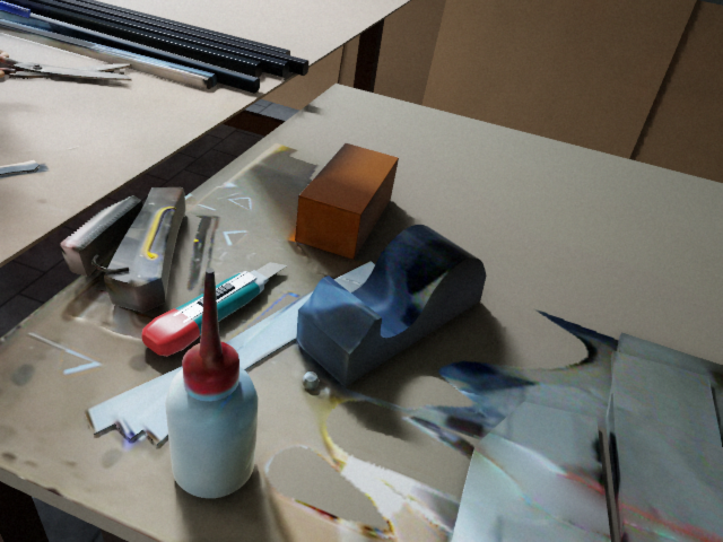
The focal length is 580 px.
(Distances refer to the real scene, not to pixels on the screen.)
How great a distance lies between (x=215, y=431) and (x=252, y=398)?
0.028 meters

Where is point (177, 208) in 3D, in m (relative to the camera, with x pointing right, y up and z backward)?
(-0.180, 0.061, -0.571)

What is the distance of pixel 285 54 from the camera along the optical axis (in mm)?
859

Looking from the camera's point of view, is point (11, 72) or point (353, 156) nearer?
point (353, 156)

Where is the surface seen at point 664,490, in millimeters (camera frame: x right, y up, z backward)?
(210, -152, -404)

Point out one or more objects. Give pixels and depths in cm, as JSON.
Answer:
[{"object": "orange carton", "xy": [348, 208], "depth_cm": 55.8}, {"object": "teal utility knife", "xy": [175, 332], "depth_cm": 45.0}, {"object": "dark blue tape dispenser", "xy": [437, 281], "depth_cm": 47.5}, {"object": "long dark bar", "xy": [151, 52], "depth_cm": 80.0}, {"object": "glue bottle", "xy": [202, 440], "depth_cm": 32.6}]

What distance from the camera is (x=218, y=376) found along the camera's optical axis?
31.3 centimetres

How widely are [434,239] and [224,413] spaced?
251 mm

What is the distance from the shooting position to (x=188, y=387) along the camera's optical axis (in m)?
0.320

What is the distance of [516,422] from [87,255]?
373 millimetres

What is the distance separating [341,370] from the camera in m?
0.447

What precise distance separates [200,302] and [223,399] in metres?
0.169

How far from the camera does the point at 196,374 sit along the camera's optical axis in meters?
0.312

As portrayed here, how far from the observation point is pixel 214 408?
0.322 metres

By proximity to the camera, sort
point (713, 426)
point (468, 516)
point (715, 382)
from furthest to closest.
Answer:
point (715, 382), point (713, 426), point (468, 516)

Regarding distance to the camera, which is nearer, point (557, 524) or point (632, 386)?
point (557, 524)

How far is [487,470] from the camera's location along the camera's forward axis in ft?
1.328

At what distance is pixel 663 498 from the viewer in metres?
0.399
